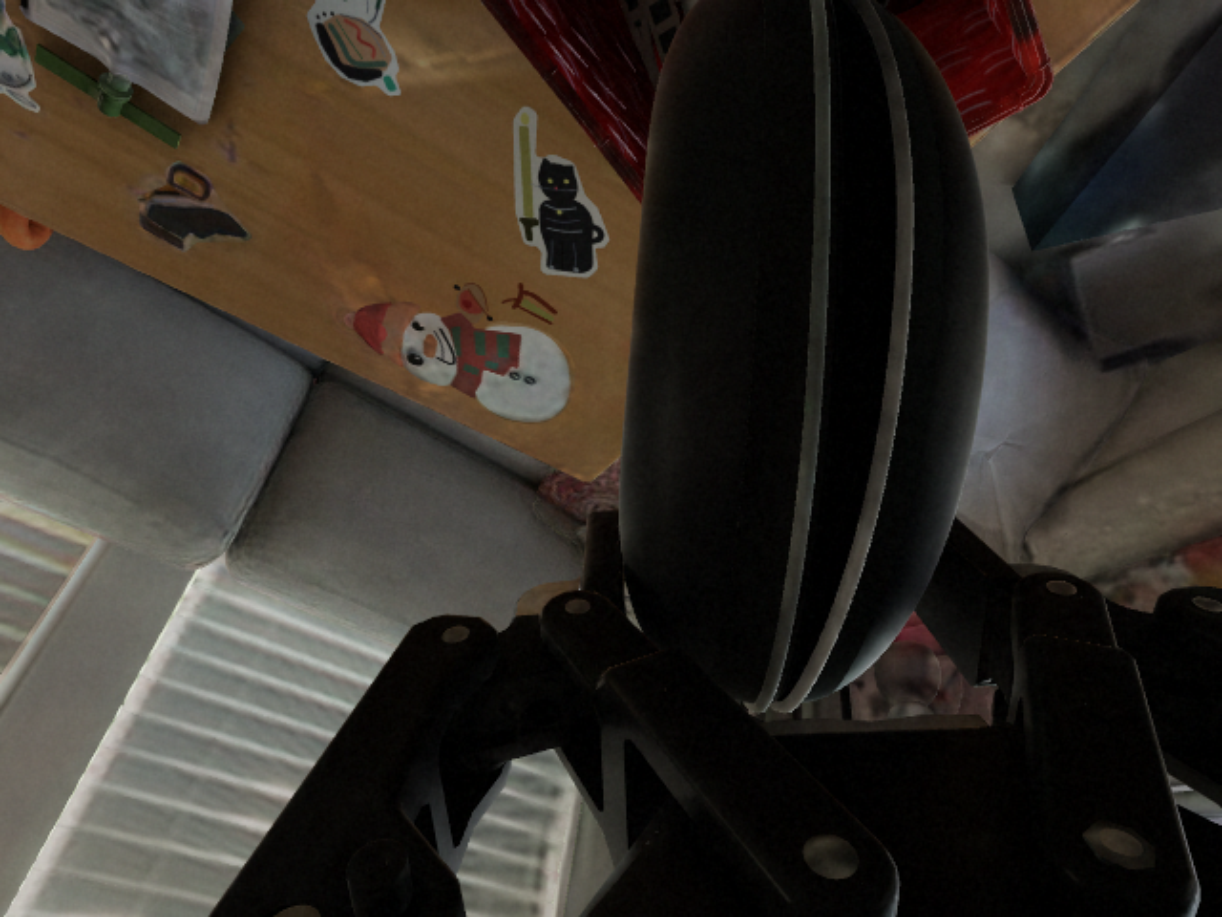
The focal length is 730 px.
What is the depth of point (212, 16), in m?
0.312
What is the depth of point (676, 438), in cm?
11.7
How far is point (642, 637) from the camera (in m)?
0.105
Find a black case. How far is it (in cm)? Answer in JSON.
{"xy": [820, 442], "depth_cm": 11.2}
